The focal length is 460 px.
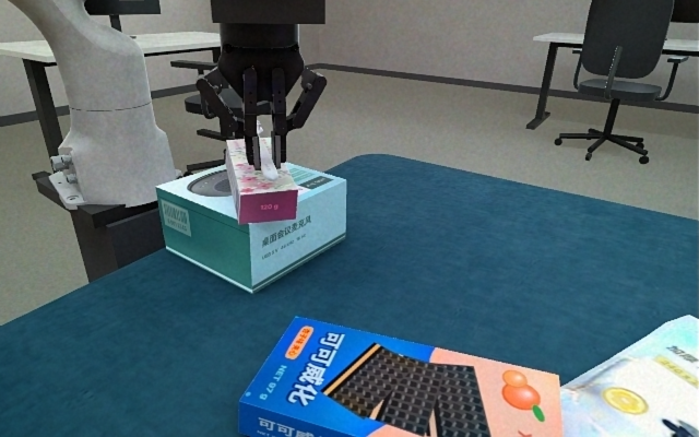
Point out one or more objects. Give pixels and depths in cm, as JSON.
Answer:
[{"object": "speakerphone box", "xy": [202, 208], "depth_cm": 51.8}, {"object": "white toothbrush", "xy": [272, 172], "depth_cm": 46.8}]

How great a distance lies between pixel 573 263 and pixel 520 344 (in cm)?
19.7

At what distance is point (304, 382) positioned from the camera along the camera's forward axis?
33.9cm

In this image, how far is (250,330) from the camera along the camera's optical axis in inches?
18.20

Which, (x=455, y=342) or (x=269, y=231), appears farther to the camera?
(x=269, y=231)

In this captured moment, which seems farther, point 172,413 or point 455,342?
point 455,342

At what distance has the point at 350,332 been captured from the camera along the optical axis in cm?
38.6

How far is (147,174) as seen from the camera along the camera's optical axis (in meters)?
0.692

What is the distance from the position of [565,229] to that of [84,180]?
2.316 feet

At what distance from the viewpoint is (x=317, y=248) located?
58.9cm

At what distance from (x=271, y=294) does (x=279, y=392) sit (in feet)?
0.639

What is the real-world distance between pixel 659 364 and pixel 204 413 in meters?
0.397

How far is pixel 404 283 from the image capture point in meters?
0.544

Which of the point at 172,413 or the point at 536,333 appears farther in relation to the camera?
the point at 536,333

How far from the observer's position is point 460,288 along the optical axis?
53.6cm

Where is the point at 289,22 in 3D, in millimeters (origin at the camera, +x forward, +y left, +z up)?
(373, 48, 159)

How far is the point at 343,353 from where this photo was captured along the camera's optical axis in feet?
1.198

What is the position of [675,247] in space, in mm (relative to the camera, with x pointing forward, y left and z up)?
(639, -454, -40)
